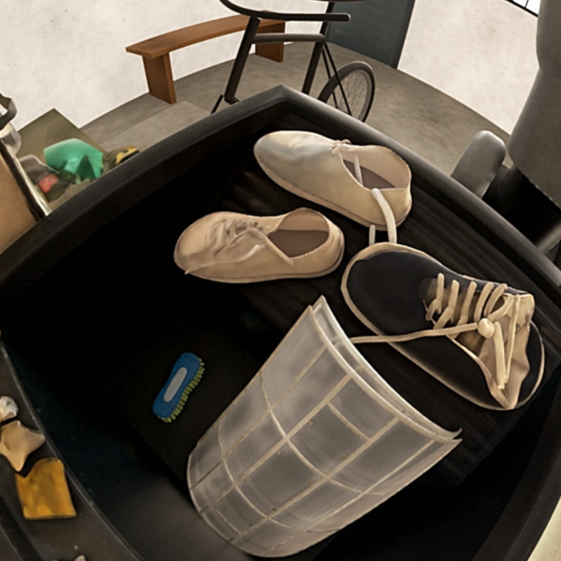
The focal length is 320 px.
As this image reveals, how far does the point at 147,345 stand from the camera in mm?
499

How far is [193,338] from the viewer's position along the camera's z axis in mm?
516

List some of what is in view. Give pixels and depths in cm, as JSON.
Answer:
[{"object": "black sneaker", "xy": [439, 330], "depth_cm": 25.5}, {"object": "beige sneaker", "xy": [265, 242], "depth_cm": 31.8}, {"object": "translucent curved grid panel", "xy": [309, 412], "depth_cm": 27.5}]

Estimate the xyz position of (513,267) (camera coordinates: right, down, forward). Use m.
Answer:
(0.276, -0.017, 0.308)

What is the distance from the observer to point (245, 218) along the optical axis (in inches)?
14.14

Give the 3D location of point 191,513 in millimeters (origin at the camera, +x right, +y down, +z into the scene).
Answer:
(-108, 293, 315)

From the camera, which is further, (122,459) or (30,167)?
(30,167)

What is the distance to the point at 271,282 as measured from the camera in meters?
0.379

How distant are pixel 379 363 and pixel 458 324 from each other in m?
0.111

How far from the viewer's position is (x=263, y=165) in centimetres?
37.8

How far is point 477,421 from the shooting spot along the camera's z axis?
0.951 ft

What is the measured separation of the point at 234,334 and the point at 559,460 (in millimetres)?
469

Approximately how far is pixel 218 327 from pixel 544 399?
0.493 meters

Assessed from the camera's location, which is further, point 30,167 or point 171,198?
point 30,167

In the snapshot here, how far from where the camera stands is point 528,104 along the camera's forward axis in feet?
0.848

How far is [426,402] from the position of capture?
1.018 feet

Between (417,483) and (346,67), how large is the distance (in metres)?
1.467

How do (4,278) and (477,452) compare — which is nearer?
(4,278)
